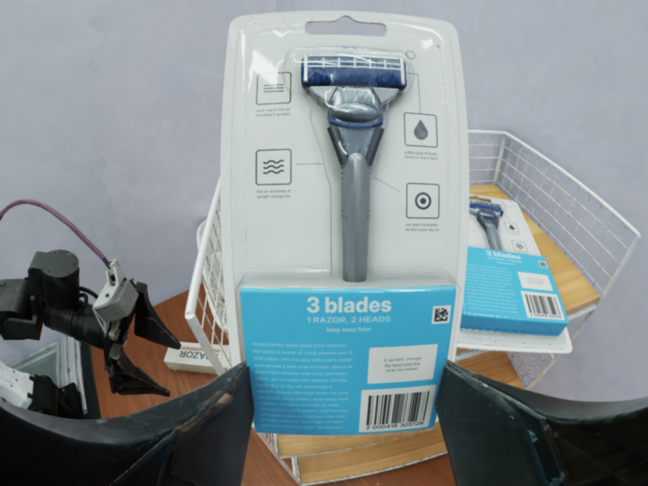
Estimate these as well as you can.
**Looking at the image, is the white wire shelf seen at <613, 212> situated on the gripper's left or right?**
right

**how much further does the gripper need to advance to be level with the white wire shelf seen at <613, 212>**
8.4 cm

